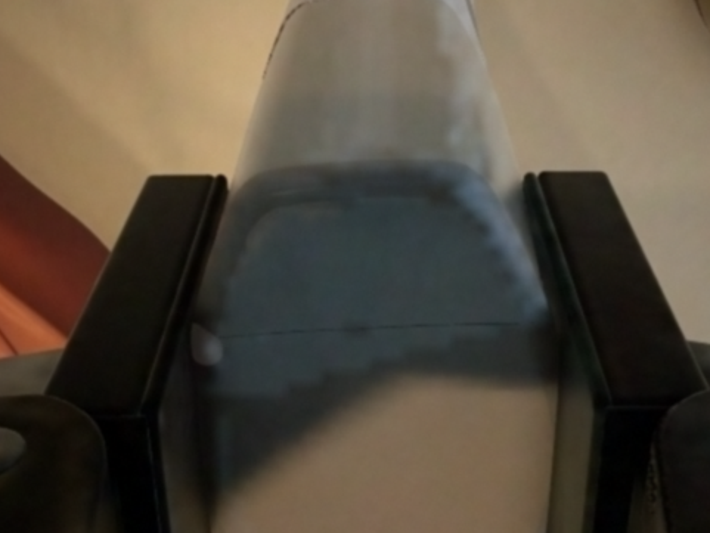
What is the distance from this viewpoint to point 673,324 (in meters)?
0.07

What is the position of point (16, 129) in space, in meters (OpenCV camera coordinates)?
(-0.077, -0.031, 0.249)

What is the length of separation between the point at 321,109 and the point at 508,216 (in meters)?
0.02

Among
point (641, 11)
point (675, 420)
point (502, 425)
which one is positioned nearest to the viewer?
point (675, 420)

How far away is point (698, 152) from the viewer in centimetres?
25.1

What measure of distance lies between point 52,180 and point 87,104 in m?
0.02

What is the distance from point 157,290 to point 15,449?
0.02m

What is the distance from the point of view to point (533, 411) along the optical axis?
0.08 meters

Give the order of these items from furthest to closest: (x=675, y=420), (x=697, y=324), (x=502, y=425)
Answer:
(x=697, y=324)
(x=502, y=425)
(x=675, y=420)

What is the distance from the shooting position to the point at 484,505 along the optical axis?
8.4cm

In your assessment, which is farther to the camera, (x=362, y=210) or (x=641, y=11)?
(x=641, y=11)

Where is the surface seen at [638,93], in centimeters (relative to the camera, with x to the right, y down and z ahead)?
(6.3, -3.9, 24.5)

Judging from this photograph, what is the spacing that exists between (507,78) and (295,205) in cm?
17.9

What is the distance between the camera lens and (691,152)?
0.25m

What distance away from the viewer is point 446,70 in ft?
0.29

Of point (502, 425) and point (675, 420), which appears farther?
point (502, 425)

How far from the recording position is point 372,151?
0.243 feet

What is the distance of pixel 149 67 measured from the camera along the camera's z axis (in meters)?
0.24

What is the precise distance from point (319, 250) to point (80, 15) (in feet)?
0.59

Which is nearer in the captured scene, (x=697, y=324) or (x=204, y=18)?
(x=204, y=18)

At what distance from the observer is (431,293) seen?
7.5 centimetres

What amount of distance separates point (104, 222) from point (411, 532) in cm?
18.9

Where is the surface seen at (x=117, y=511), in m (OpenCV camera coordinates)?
(-0.014, 0.014, 0.065)
